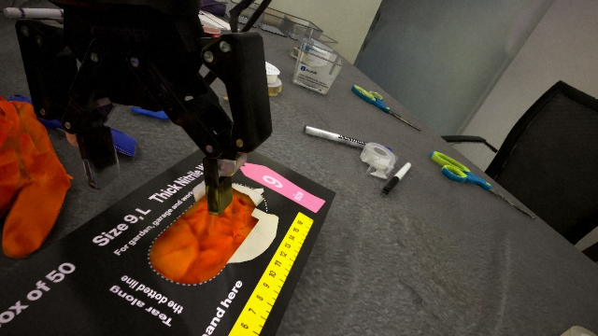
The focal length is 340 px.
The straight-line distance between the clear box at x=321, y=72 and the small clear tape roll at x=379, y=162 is 0.304 m.
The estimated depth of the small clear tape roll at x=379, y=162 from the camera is 0.502 m.
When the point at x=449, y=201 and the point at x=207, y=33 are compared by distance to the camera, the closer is the point at x=449, y=201.
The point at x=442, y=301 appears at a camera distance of 0.338 m.
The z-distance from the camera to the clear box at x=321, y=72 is 0.721 m.
